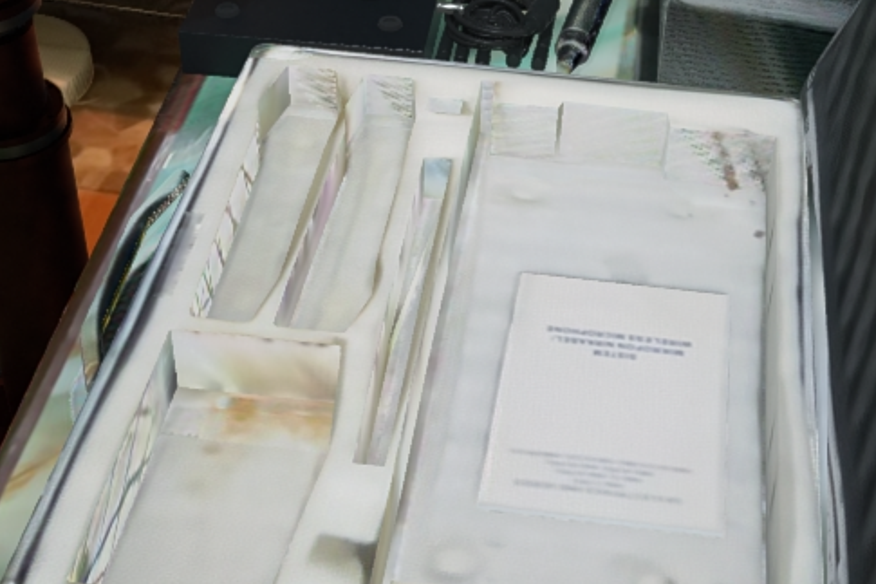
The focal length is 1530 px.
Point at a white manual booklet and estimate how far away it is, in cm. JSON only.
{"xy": [600, 425], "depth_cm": 104.8}
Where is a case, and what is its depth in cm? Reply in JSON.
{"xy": [349, 404], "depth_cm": 98.6}
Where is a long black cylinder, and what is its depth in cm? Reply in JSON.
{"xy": [586, 22], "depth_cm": 142.5}
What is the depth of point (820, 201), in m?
1.143
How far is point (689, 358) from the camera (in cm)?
110.1
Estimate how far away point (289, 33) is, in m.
1.366
